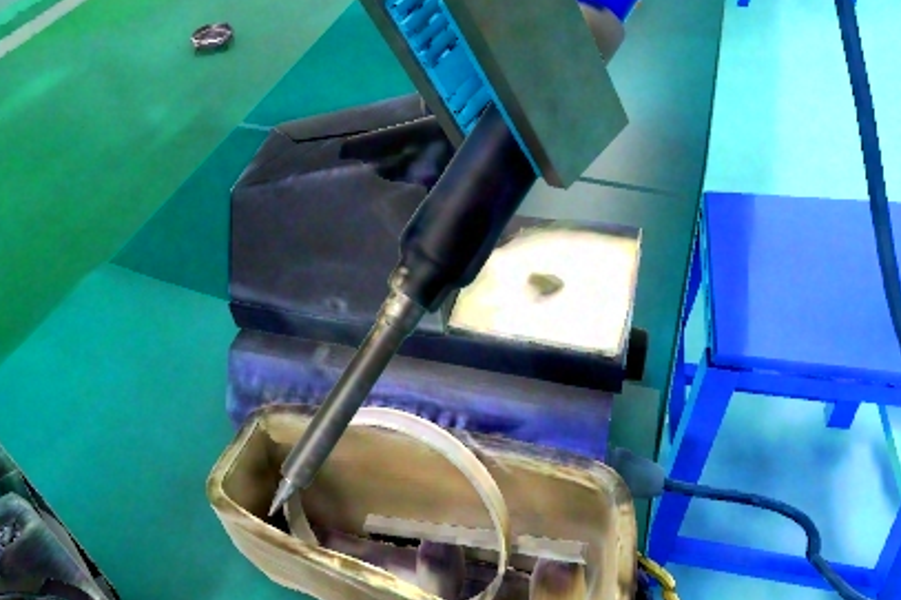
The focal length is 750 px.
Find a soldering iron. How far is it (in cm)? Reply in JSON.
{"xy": [450, 233], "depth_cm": 16.0}
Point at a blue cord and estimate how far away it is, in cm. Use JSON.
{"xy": [873, 182], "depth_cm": 21.5}
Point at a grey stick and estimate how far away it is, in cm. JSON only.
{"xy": [412, 534], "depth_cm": 27.1}
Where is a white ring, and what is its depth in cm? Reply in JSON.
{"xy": [432, 430], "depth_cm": 24.5}
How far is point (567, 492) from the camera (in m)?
0.251
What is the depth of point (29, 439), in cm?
38.7
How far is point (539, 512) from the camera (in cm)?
27.0
